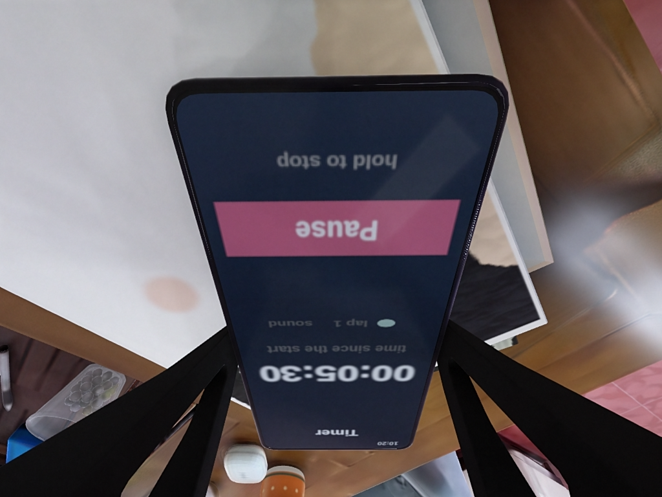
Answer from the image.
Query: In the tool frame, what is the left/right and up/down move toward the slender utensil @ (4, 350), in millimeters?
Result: Left 360 millimeters, then down 163 millimeters.
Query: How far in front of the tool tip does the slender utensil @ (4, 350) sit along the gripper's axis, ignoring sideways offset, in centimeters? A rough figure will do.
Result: 14 centimeters.
